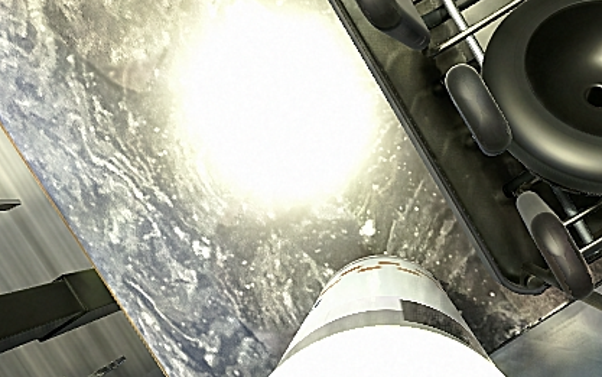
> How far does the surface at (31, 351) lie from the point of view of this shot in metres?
About 1.278 m
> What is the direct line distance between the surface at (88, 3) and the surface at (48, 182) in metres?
About 0.097 m
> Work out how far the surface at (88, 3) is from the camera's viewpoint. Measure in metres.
About 0.339 m
